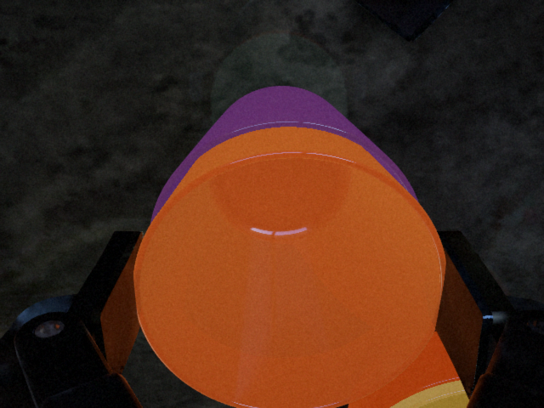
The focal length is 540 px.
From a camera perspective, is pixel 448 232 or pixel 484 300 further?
pixel 448 232

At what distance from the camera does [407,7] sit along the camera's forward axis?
20.0 cm

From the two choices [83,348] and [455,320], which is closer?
[83,348]

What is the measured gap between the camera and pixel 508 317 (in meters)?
0.100

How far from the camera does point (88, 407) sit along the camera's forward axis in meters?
0.074

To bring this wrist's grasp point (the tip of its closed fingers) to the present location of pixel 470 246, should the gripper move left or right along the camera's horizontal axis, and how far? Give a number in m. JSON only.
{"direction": "right", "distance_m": 0.043}

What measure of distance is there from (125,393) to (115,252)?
5.5 cm

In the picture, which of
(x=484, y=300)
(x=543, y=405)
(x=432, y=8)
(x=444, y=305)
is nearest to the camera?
(x=543, y=405)

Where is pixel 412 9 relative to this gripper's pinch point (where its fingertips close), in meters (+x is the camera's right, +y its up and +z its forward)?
(0.048, 0.085, 0.050)

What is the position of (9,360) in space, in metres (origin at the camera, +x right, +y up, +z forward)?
(-0.047, -0.028, 0.097)

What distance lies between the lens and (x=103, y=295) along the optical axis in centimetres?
11.0

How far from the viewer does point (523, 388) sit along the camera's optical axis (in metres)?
0.077

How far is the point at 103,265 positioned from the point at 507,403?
0.085 m

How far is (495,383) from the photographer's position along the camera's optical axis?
7.8cm

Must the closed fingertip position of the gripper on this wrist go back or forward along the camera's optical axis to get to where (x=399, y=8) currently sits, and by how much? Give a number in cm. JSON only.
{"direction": "forward", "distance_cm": 5.0}

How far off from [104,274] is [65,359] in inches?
1.19

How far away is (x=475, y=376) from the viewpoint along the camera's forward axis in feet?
0.360

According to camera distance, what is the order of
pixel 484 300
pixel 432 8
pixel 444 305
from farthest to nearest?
pixel 432 8 → pixel 444 305 → pixel 484 300

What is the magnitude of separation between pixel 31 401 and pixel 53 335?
0.012 m

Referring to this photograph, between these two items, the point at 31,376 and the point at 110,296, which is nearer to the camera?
the point at 31,376

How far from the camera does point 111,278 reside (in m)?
0.116

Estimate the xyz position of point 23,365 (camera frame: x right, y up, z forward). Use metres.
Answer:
(-0.041, -0.027, 0.088)

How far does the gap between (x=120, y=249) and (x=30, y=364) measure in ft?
0.140

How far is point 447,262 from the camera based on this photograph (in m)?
0.126

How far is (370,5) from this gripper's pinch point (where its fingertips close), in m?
0.103

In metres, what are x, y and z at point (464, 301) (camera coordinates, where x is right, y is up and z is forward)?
(0.041, -0.021, 0.115)
